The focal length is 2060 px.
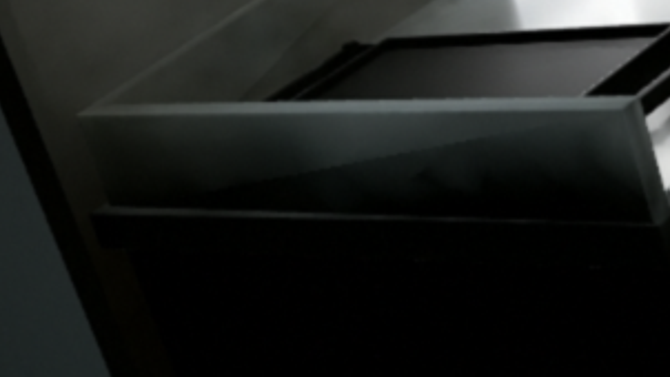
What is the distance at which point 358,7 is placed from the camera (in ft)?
7.619

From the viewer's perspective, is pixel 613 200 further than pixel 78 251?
No

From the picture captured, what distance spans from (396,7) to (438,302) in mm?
627

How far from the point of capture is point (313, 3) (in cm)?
227.2

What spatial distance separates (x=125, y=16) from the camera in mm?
2125

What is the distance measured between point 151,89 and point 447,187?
46.9 cm

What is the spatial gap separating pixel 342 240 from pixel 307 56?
45.7cm

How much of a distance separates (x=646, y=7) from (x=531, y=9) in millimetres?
167

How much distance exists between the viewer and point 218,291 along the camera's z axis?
202.8 centimetres

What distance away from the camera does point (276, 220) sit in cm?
190.2

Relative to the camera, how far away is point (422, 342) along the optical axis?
1860mm

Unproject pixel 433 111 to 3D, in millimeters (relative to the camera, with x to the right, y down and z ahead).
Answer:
(82, -64, 1715)

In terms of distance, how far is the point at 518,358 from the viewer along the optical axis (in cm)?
178.6

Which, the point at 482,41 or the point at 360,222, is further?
the point at 482,41

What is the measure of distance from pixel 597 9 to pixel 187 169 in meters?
0.490

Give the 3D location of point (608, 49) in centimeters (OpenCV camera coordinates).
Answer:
(26.0, -13.2, 194.9)

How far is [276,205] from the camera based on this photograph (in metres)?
1.911

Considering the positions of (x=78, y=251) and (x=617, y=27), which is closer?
(x=617, y=27)

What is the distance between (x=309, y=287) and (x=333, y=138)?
180 mm

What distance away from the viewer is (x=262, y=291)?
1.981 metres

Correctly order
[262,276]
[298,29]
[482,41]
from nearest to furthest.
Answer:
1. [262,276]
2. [482,41]
3. [298,29]

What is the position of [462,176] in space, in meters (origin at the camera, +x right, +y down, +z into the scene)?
(0.107, -0.010, 1.726)

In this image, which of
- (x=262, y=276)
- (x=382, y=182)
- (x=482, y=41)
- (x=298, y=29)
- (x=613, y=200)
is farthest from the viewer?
(x=298, y=29)
